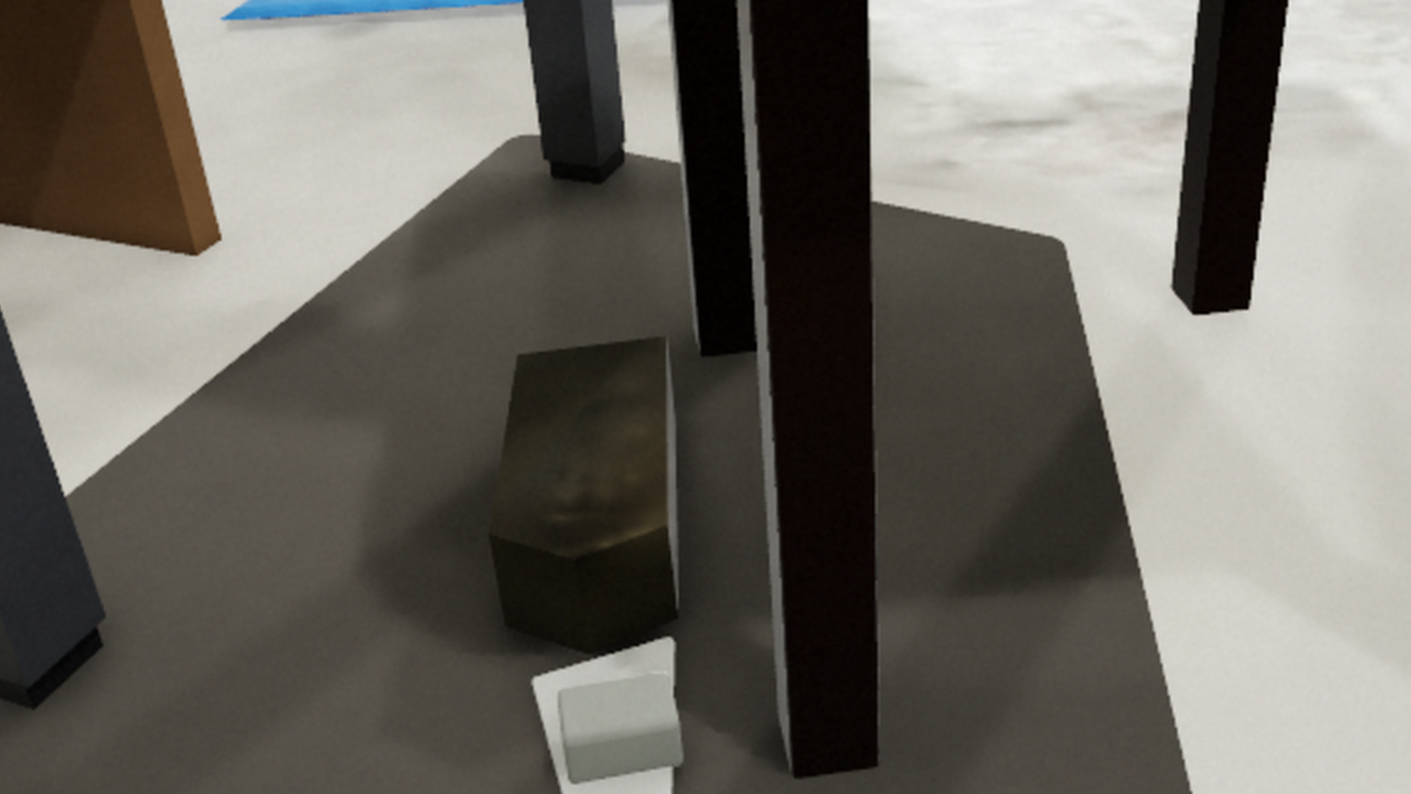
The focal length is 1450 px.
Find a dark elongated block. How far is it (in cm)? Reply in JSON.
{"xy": [573, 433], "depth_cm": 78.4}
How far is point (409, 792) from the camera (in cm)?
64.9
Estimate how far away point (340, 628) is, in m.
0.747
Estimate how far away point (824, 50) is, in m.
0.484
